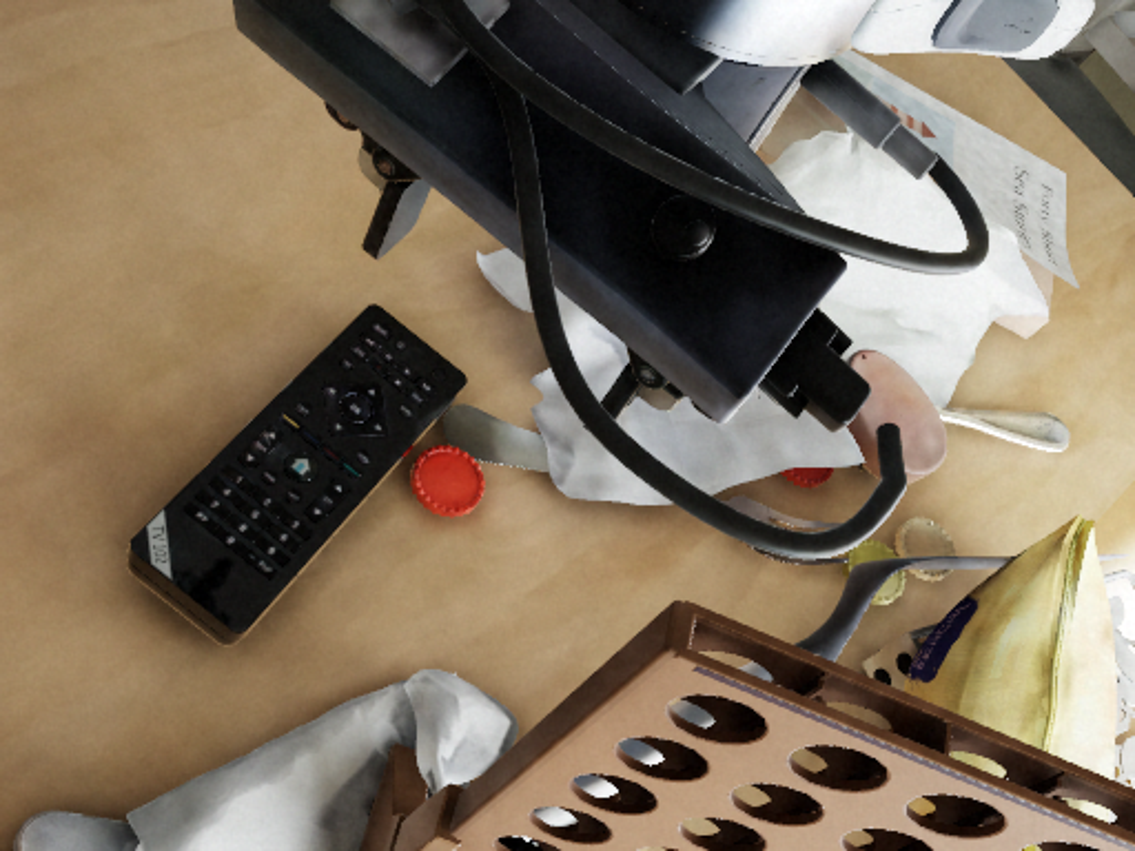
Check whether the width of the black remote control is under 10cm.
yes

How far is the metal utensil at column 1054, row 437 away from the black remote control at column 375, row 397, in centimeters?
39.3cm

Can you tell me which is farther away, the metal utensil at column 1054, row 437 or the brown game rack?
the metal utensil

